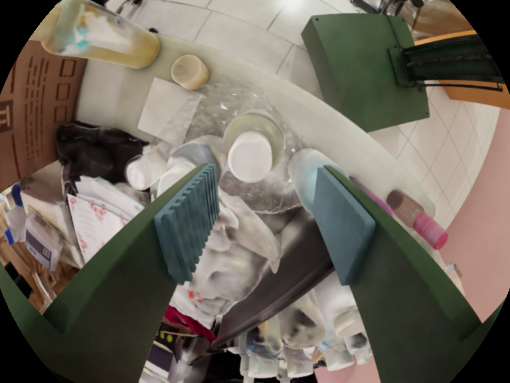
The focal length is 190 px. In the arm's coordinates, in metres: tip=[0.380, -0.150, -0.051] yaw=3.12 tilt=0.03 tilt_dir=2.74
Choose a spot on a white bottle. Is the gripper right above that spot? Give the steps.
White bottle: at (136, 176)
Going straight down, the gripper lands at: (263, 165)
Offset right in the image ≈ -0.161 m
Offset up in the image ≈ -0.034 m
Image right, in the arm's axes = (cos(yaw), sin(yaw)) = (cos(3.12), sin(3.12)) = (-1.000, 0.022)
Image up, in the arm's axes = (-sin(yaw), cos(yaw)) = (-0.022, -1.000)
Move = offset right × image right + offset up × image up = -0.161 × (-1.000, 0.022) + (-0.034) × (-0.022, -1.000) = (0.162, 0.030) m
Goal = tip + move = (0.380, -0.150) + (0.162, 0.030) = (0.542, -0.120) m
Distance to move = √(0.162² + 0.030²) = 0.165 m
Lined up (within 0.02 m)? 0.165 ≥ 0.02, so no
